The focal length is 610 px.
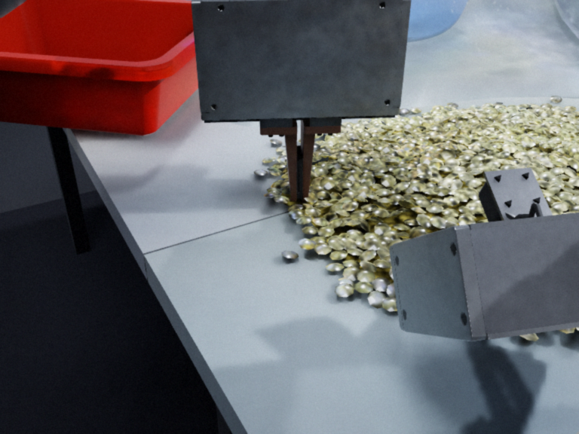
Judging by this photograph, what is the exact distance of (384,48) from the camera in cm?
41.6

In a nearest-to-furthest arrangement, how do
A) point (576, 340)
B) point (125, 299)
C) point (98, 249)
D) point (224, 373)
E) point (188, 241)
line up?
point (224, 373) → point (576, 340) → point (188, 241) → point (125, 299) → point (98, 249)

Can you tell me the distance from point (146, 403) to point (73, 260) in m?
0.582

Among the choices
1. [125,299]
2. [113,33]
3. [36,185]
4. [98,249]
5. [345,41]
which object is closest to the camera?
[345,41]

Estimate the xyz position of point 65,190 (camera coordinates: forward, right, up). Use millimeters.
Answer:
(1599, -588, 70)

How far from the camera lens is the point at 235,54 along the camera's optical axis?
1.351 ft

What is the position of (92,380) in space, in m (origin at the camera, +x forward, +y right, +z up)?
(1.319, -0.427, -0.355)

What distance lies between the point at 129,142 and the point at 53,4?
28.3cm

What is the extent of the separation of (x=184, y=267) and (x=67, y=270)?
133.5 cm

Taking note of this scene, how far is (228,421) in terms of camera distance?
1.115ft

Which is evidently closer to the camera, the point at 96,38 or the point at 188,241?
the point at 188,241

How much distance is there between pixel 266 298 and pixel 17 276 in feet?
4.673

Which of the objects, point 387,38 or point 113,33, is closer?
point 387,38

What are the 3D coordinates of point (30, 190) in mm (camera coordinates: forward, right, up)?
(2013, -855, 88)

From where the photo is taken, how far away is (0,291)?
157.4 cm

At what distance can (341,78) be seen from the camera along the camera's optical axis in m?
0.426

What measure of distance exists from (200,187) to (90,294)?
1151mm

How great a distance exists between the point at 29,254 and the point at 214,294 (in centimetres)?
147.7

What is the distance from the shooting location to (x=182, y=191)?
0.514m

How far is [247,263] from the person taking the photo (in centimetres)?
42.9

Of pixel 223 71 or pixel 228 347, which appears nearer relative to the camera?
pixel 228 347

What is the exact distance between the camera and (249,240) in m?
0.453

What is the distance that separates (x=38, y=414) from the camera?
1.242 m
